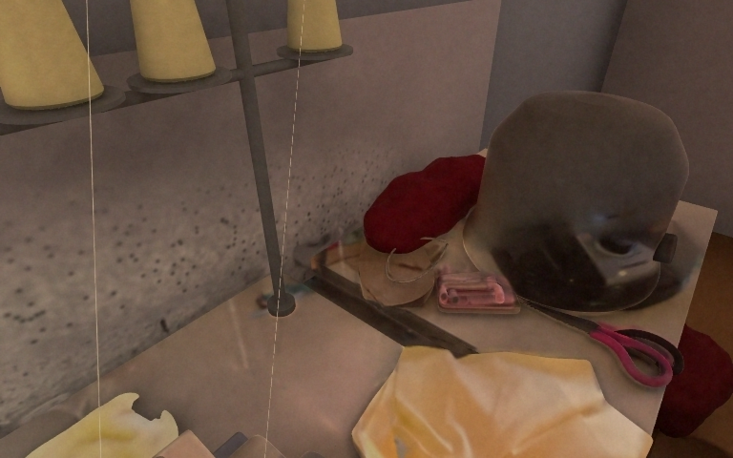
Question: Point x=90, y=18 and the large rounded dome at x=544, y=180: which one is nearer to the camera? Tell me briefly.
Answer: Closer: point x=90, y=18

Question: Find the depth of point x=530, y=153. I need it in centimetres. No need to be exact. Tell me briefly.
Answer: Around 55 cm.

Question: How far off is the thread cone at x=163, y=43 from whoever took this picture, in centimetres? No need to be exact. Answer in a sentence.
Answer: The camera is 35 cm from the thread cone at x=163, y=43.

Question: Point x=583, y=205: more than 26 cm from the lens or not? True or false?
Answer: true

